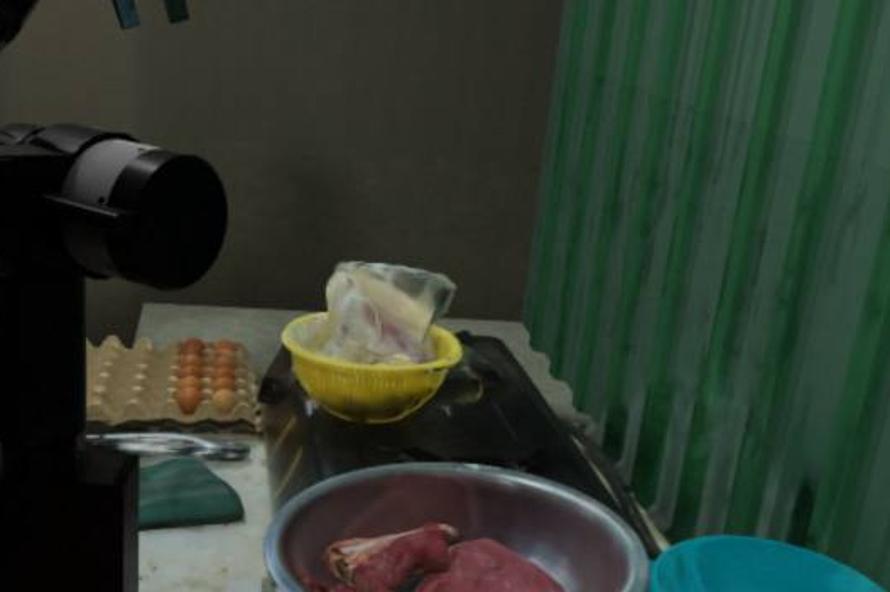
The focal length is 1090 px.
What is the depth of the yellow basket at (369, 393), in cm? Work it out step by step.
Physical size ≈ 18.2 cm
Opposite edges: (292, 361), (443, 378)
Apparent size = √((443 - 292)² + (378 - 361)²) = 152 px
Distance from the camera = focal length × physical size / apparent size = 1090 × 18.2 / 152 = 130.5 cm
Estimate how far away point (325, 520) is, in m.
0.978
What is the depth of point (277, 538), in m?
0.896
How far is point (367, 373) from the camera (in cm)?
123.1
